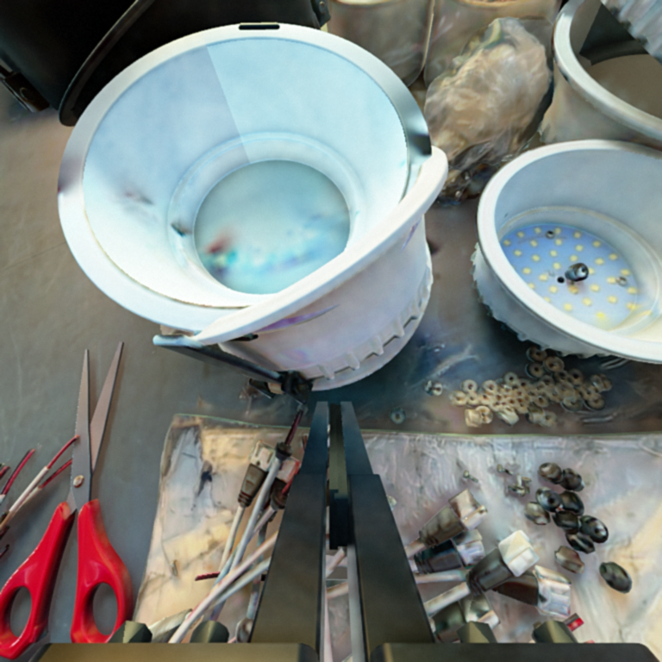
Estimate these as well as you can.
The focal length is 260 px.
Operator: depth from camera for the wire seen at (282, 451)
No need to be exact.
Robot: Around 13cm
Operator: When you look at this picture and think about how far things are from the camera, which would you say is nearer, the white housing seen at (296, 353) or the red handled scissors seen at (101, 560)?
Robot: The white housing
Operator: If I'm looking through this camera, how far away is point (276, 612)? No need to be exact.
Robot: Around 3cm
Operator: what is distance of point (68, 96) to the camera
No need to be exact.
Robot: Around 11cm
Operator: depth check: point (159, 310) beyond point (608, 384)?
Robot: No
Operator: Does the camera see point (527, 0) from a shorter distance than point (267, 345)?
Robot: No
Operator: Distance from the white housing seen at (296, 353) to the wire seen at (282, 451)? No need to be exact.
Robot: Around 8cm
